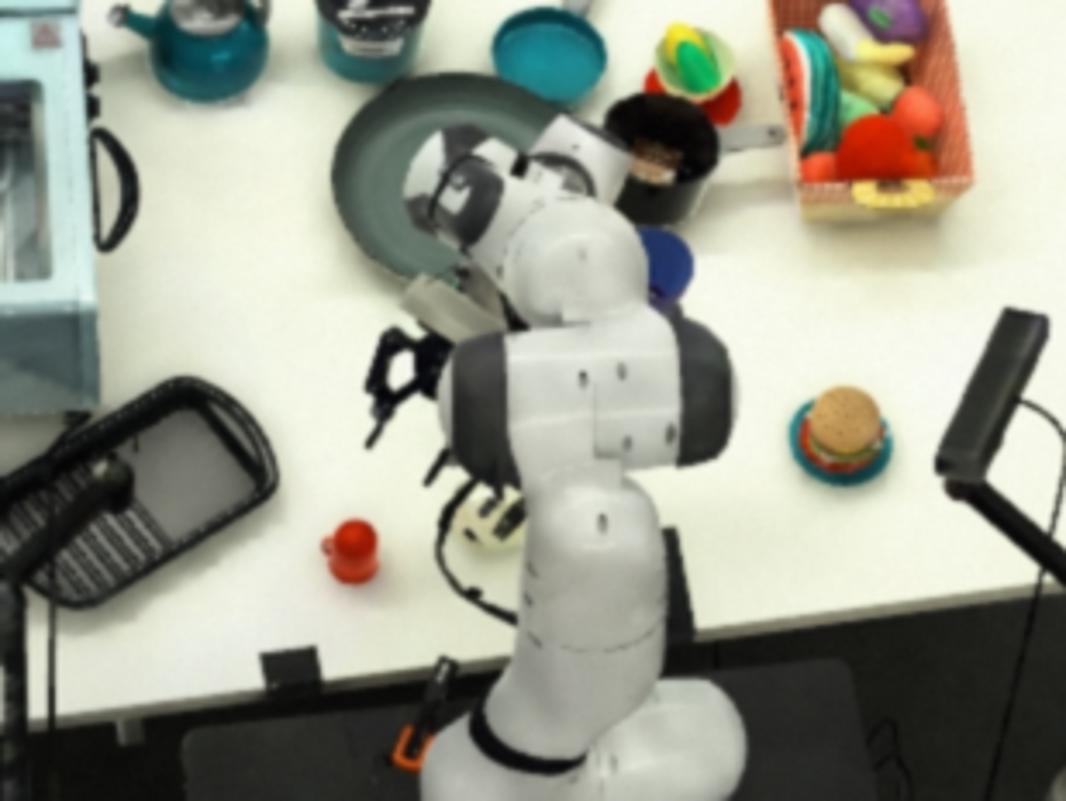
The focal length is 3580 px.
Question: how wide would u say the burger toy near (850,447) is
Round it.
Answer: ~8 centimeters.

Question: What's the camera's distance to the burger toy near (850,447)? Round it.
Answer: ~331 centimeters.

